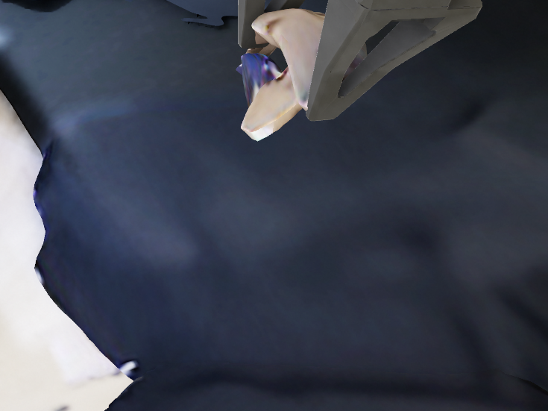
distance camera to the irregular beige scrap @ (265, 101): 1042 millimetres.
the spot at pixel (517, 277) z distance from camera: 1105 millimetres.
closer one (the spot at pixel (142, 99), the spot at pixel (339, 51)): The spot at pixel (339, 51).
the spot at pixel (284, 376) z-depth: 1085 millimetres.
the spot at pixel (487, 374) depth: 1083 millimetres.
